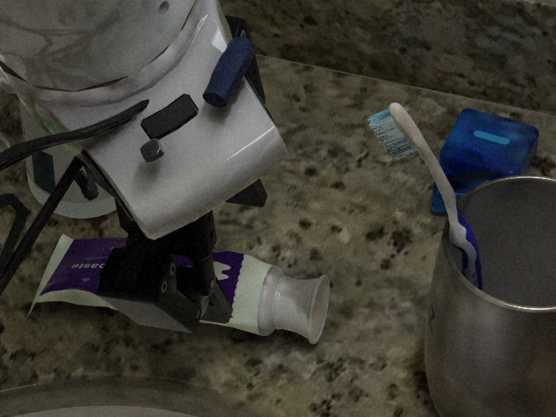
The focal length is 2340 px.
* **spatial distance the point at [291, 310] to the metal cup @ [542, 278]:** 11.8 cm
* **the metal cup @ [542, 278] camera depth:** 109.0 cm
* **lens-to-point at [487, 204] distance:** 104.6 cm
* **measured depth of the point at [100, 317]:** 112.4 cm
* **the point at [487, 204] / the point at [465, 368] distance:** 7.6 cm
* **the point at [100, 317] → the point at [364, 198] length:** 15.0 cm
